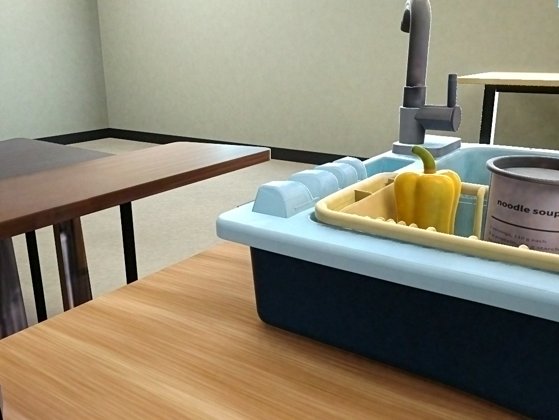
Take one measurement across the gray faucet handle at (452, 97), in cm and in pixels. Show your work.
Actual span ≈ 5.6 cm
Edge pixels: (449, 73), (457, 130)
Span in the image = √((457 - 449)² + (130 - 73)²) = 58 px
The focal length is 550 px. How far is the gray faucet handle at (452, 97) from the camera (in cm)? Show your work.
Distance = focal length × actual span / span in the image = 550 × 5.6 / 58 = 53.1 cm
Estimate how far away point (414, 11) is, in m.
0.54
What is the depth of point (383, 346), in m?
0.34
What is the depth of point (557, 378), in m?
0.28
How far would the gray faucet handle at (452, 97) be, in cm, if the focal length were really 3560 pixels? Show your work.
Distance = focal length × actual span / span in the image = 3560 × 5.6 / 58 = 343.7 cm
